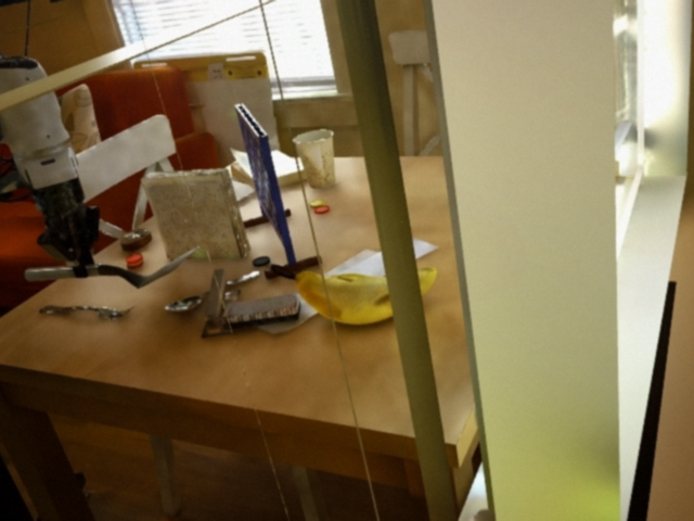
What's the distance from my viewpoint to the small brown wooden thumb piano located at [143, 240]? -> ~1.48 m
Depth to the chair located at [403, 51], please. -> ~2.18 m
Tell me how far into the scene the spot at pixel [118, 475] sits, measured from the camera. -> ~2.01 m
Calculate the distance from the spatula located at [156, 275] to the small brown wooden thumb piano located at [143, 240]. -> ~0.35 m
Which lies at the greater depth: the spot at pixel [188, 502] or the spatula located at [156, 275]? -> The spot at pixel [188, 502]
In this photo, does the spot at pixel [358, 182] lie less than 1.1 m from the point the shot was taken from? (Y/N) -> N
